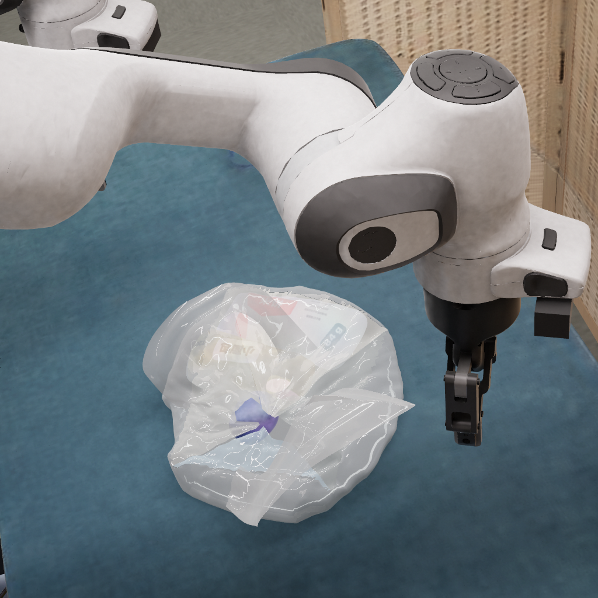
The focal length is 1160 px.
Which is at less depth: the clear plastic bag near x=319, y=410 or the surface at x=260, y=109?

the surface at x=260, y=109

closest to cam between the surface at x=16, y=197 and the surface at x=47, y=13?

the surface at x=16, y=197

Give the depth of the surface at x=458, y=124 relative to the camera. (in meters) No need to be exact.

0.74 m

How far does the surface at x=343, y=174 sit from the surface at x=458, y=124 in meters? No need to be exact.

0.08 m

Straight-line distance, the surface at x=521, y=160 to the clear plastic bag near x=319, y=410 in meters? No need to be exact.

0.47 m

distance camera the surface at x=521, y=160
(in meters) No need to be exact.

0.78 m

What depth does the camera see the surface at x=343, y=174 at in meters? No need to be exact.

0.75 m

